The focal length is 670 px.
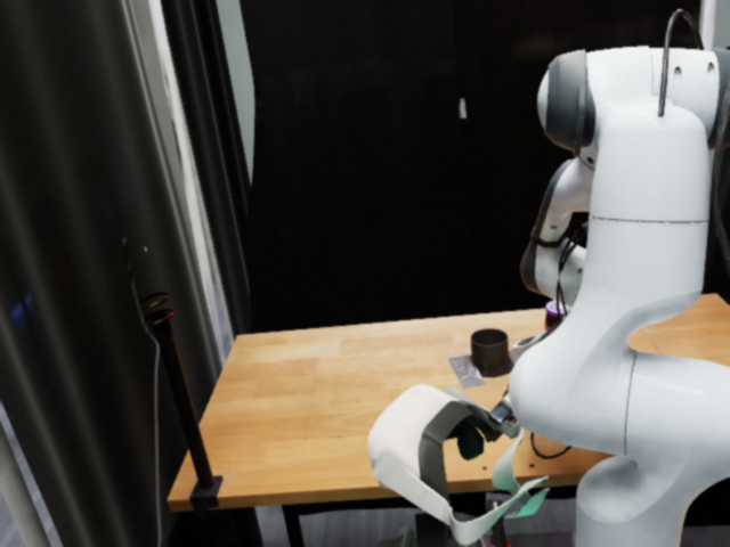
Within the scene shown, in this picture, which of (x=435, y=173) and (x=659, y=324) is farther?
(x=435, y=173)

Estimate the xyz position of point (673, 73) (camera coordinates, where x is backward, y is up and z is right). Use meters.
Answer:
(-0.673, 0.201, 0.310)

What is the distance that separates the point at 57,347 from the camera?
0.929 m

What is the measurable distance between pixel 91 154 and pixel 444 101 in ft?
2.889

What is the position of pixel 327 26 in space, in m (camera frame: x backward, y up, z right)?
(-1.618, 0.596, -0.090)

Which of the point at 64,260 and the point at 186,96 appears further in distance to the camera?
the point at 186,96

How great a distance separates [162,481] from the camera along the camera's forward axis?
129.0 centimetres

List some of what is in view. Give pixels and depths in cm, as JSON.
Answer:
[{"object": "white vr headset", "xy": [406, 454], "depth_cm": 84.9}, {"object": "black jar holder", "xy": [495, 352], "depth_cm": 140.4}]

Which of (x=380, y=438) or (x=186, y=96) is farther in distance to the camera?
(x=186, y=96)

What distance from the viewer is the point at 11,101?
0.891 m

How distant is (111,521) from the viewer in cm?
102.3

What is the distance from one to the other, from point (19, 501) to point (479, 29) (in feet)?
4.640

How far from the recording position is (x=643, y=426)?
64.2 centimetres

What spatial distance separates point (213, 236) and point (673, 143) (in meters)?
2.046

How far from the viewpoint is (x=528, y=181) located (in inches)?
71.22

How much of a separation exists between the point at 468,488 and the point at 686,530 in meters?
0.337

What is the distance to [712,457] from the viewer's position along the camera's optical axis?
24.58 inches

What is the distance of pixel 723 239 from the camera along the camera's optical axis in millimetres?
623
